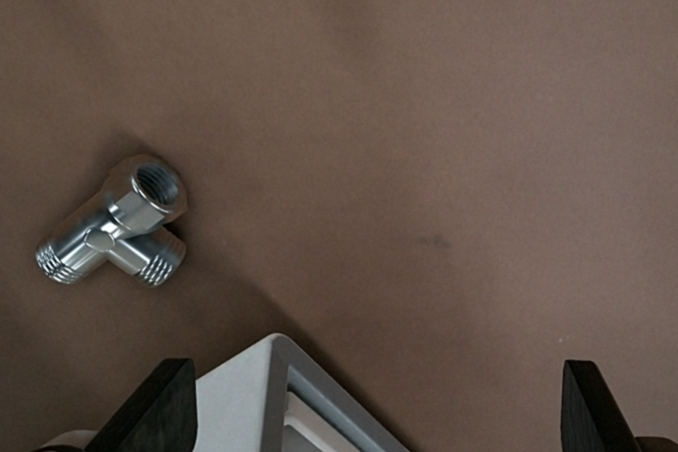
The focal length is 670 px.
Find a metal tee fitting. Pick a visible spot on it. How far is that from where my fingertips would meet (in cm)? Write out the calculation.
Where the fingertips would meet: at (382, 375), depth: about 16.2 cm
Metal tee fitting: at (133, 184), depth: about 22.4 cm
Forward = object depth - fingertip depth = 22.4 - 16.2 = 6.2 cm
Right of the fingertips: about -8.7 cm
Down from the fingertips: about -4.4 cm
Straight-line distance = sqrt(forward^2 + right^2 + down^2) = sqrt(6.2^2 + (-8.7)^2 + (-4.4)^2) = 11.6 cm
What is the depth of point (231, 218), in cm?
26.0
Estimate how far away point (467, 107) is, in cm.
24.6
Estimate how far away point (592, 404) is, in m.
0.13
